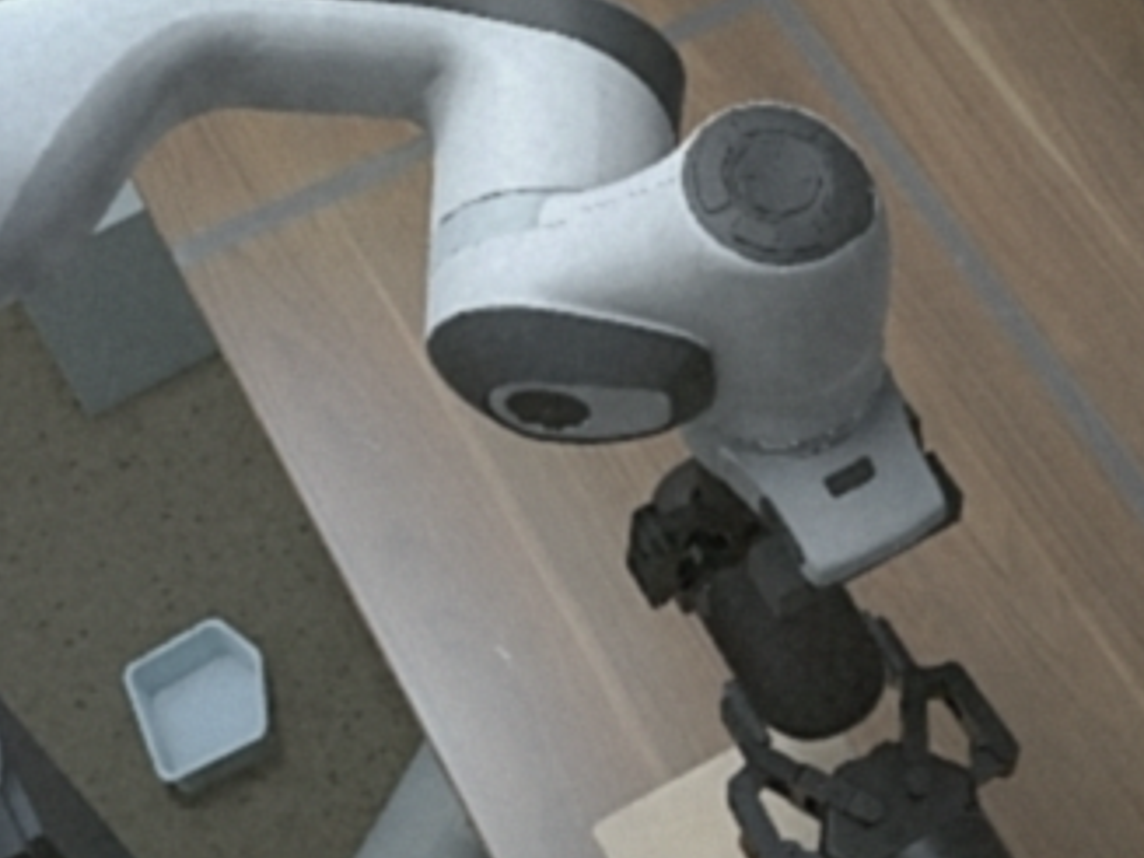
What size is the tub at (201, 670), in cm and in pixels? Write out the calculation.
True size ≈ 14.6 cm
Opposite edges: (175, 638), (236, 773)
Apparent size = √((236 − 175)² + (773 − 638)²) = 148 px
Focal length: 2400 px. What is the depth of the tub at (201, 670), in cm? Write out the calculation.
Depth = focal length × true size / apparent size = 2400 × 14.6 / 148 = 236.8 cm
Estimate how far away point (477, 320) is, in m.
0.887
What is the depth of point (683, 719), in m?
1.472
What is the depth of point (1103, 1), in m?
1.722
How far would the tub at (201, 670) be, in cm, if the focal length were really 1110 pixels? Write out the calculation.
Depth = focal length × true size / apparent size = 1110 × 14.6 / 148 = 109.5 cm
